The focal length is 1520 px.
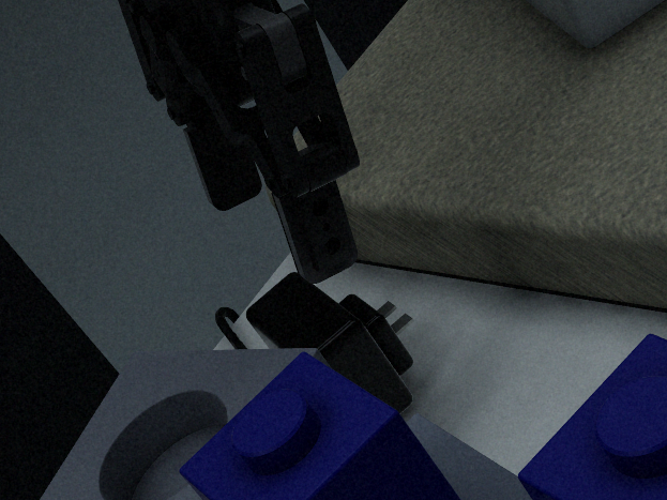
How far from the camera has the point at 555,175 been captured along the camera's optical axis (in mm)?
586

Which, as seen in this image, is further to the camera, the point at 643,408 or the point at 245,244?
the point at 245,244

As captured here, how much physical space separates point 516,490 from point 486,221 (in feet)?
0.605

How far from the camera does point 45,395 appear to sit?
37.40 inches

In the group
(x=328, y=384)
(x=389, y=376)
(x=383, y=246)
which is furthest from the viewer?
(x=383, y=246)

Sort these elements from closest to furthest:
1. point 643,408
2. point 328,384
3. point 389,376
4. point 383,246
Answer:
1. point 643,408
2. point 328,384
3. point 389,376
4. point 383,246

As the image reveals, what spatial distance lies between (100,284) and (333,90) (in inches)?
72.95

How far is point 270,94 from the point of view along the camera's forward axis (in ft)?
1.583

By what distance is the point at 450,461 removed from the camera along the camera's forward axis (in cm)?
45.0

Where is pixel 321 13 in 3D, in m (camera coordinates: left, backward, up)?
(0.009, -1.220, 0.190)

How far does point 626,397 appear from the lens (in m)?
0.331

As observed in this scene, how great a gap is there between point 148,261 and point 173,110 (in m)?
1.705

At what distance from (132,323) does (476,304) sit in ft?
5.212

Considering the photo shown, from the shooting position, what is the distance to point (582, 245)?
56.5 cm

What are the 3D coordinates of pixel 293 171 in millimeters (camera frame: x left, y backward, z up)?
(13, -494, 25)

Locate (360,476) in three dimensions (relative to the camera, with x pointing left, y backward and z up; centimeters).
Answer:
(-0.7, -37.8, -5.7)

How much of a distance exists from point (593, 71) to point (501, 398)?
144mm

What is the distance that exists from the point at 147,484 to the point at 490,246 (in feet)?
0.545

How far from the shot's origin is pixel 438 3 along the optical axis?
0.735 metres

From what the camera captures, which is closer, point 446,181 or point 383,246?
point 446,181

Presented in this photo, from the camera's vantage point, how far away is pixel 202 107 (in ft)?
1.953

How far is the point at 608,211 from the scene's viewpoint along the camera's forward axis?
555 millimetres

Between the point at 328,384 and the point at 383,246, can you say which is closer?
the point at 328,384
